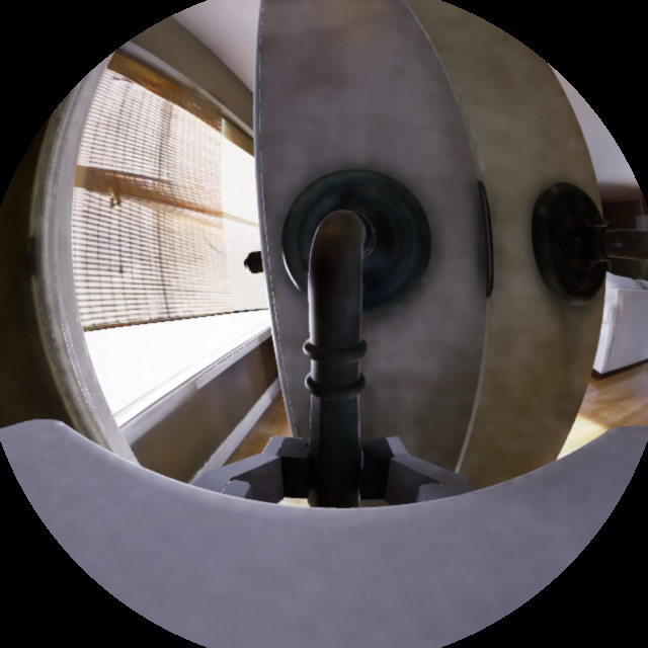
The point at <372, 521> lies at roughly 28 mm from the camera.
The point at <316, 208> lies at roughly 95 mm from the camera.
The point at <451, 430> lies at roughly 117 mm from the camera.
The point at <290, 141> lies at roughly 96 mm from the camera.
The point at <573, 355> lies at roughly 87 mm from the camera.
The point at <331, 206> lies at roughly 94 mm from the camera.
